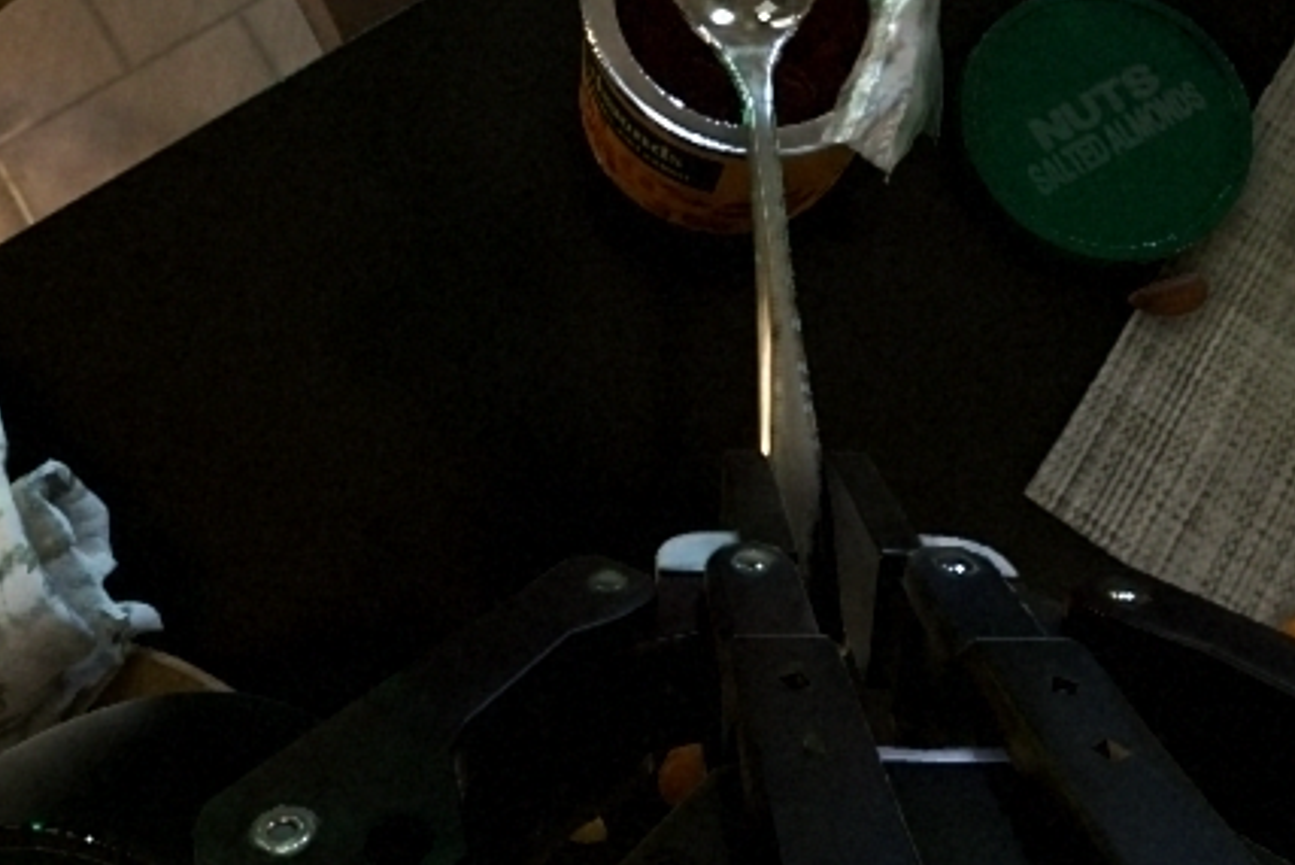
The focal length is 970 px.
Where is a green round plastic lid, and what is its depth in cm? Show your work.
Position in the image: (1072, 141)
Edge pixels: (996, 21), (1208, 233)
Apparent size = sqrt((1208 - 996)^2 + (233 - 21)^2) = 300 px
Physical size: about 8.7 cm
Depth = focal length * physical size / apparent size = 970 * 8.7 / 300 = 28.1 cm
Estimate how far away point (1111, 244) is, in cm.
28.2
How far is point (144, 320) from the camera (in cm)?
27.5
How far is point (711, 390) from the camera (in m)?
0.276
